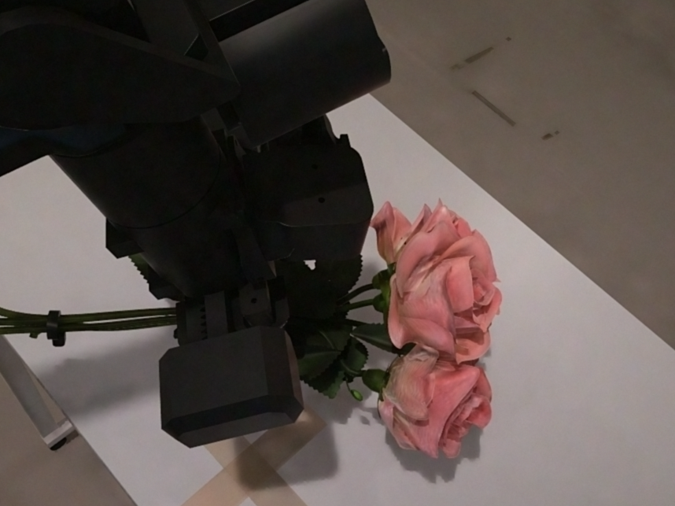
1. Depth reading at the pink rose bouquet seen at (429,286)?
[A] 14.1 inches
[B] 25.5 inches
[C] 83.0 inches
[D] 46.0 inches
[A] 14.1 inches
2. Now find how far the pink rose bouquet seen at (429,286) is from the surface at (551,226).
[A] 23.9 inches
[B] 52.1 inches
[B] 52.1 inches
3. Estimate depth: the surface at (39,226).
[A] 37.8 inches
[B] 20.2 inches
[B] 20.2 inches
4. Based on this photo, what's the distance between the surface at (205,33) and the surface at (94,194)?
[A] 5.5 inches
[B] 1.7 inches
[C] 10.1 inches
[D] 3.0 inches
[D] 3.0 inches
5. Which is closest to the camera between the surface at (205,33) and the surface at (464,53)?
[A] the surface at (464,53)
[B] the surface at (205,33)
[B] the surface at (205,33)
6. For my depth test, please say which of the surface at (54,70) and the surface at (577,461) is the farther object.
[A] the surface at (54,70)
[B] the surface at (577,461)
[B] the surface at (577,461)
